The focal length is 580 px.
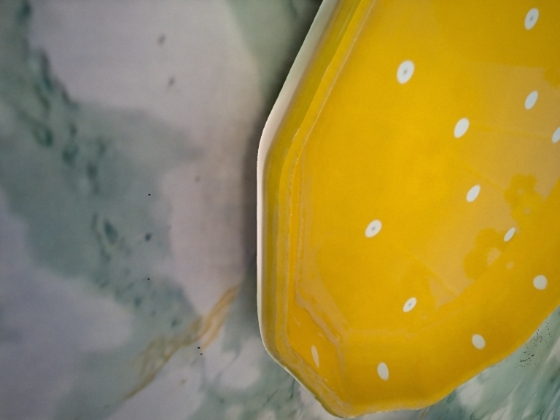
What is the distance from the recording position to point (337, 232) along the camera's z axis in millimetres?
161

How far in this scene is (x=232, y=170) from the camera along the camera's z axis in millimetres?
143

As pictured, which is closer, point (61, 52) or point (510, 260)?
point (61, 52)

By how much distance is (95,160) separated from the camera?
0.121m

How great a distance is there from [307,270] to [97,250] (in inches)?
2.27

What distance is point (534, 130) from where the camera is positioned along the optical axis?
19.2cm

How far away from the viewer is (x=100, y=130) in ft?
0.389

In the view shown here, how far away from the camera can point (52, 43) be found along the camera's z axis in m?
0.105

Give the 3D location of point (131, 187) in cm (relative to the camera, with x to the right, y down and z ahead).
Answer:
(-3.3, -0.5, 12.9)

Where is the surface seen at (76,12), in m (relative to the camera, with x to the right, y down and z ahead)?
(-0.037, -0.036, 0.105)

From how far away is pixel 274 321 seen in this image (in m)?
0.137

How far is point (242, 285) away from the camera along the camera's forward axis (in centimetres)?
16.5

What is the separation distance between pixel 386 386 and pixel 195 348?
7.2 cm

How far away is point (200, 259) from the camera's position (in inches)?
5.95

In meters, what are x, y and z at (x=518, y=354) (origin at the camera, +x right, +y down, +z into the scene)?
(0.132, 0.080, 0.320)

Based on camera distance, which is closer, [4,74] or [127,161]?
[4,74]

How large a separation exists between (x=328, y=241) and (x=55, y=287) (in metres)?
0.071

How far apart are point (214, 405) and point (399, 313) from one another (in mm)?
70

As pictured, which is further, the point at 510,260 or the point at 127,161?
the point at 510,260

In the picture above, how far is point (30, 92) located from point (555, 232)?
0.213 m

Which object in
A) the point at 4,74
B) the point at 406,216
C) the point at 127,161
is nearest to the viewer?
the point at 4,74

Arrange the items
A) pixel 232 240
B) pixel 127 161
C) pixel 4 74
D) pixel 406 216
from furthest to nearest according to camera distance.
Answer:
pixel 406 216
pixel 232 240
pixel 127 161
pixel 4 74

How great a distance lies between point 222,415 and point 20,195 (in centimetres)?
10.8
